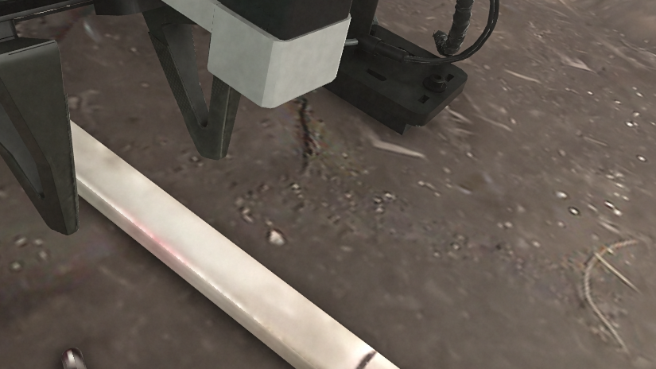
If you measured straight from the thin metal rod near (75,361) to the spot at (9,208) with a ruler, what would you get, in cm?
approximately 9.5 cm
How far back from the lens is the long wooden strip near (248,295), in cm?
approximately 31.2 cm
Determine whether the thin metal rod near (75,361) is located at a distance greater than 40 cm from the camera. True or false?
false
